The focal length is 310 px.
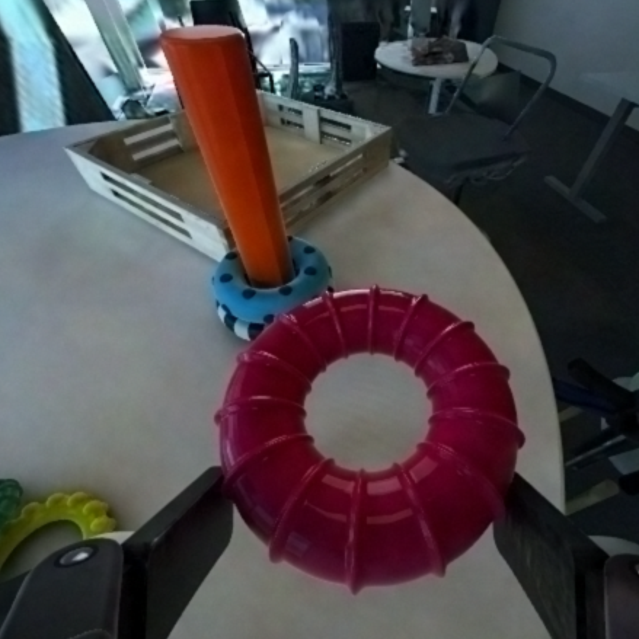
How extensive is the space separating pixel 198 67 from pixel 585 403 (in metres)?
0.442

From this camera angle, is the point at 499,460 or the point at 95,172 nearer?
the point at 499,460

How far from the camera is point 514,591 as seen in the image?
156 mm

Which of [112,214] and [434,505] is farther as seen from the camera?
[112,214]

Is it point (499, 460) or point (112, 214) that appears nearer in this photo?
point (499, 460)

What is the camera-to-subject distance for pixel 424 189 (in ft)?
1.390

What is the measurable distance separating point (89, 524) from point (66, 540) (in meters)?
0.021

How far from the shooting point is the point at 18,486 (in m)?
0.212

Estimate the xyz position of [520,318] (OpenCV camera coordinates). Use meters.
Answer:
(0.195, -0.002, 0.269)

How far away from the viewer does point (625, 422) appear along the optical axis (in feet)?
0.891

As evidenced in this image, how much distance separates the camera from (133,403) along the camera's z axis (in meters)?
0.259

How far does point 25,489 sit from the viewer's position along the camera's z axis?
229 millimetres

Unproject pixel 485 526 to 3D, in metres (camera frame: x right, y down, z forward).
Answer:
(0.042, 0.051, 0.071)

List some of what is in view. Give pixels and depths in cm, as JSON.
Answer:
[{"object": "pink ring", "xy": [267, 443], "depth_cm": 8.7}, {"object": "chair", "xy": [467, 147], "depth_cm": 122.2}, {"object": "green ring", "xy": [5, 501], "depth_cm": 20.0}, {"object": "ring holder", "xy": [230, 89], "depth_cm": 16.5}]

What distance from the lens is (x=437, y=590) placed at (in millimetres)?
163

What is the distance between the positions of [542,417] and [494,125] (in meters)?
1.653

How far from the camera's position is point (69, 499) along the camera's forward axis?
0.209 meters

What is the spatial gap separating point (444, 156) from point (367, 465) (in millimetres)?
1321
